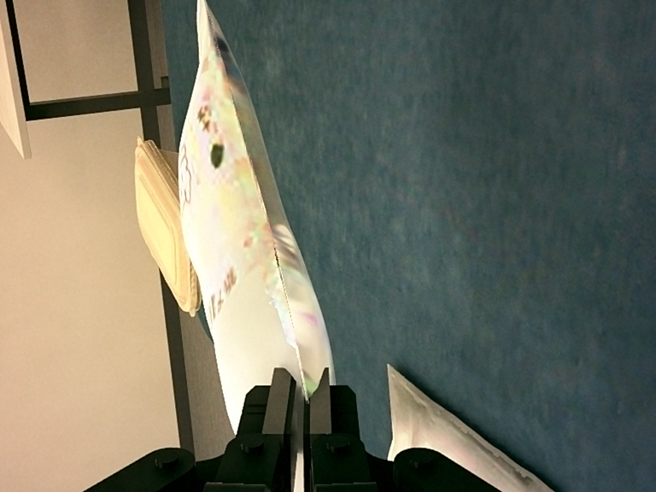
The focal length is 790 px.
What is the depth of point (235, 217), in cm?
26.2
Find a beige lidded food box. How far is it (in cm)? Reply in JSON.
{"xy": [173, 263], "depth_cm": 80.9}
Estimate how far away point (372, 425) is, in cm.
61.7
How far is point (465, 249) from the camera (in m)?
0.458
